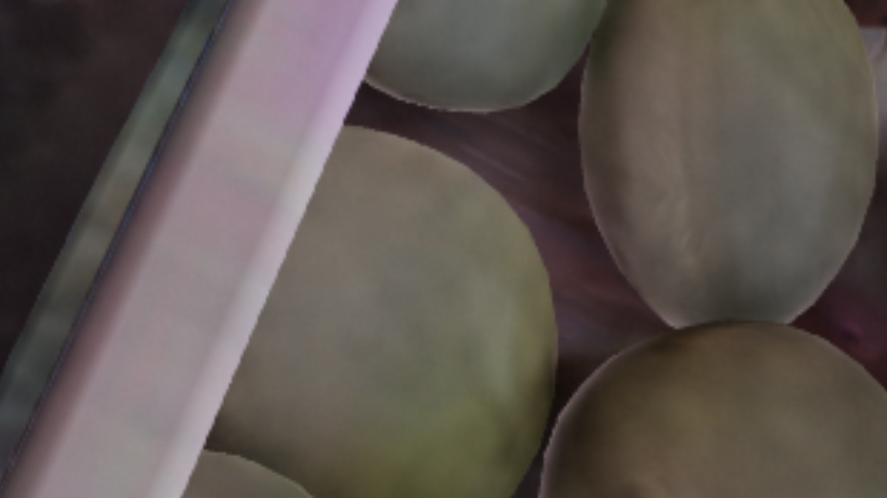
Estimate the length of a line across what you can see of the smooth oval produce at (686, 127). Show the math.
Real size ≈ 7.0 cm
Opposite edges: (578, 133), (877, 117)
Apparent size = √((877 - 578)² + (133 - 117)²) = 299 px
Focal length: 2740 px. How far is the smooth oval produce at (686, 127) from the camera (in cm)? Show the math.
Depth = focal length · real size / apparent size = 2740 · 7.0 / 299 = 64.1 cm
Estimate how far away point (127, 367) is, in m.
0.31
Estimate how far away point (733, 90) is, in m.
0.61
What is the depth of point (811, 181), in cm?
61.8
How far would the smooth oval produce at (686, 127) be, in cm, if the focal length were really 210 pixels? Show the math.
Depth = focal length · real size / apparent size = 210 · 7.0 / 299 = 4.9 cm
